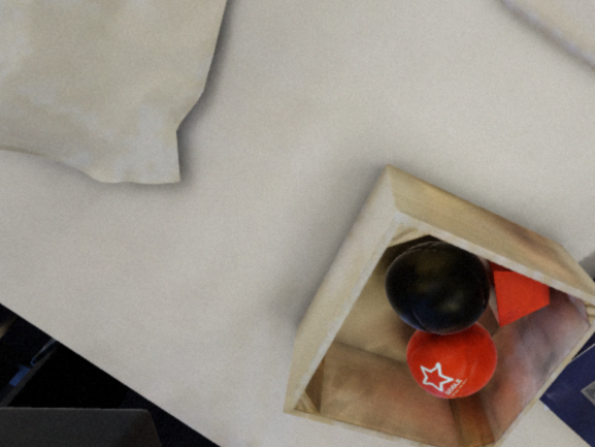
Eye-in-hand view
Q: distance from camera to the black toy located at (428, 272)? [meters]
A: 0.213
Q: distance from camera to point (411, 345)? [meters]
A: 0.256
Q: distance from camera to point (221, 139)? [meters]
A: 0.242
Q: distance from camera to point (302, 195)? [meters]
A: 0.251
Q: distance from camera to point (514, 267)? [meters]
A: 0.184
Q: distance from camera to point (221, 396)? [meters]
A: 0.332
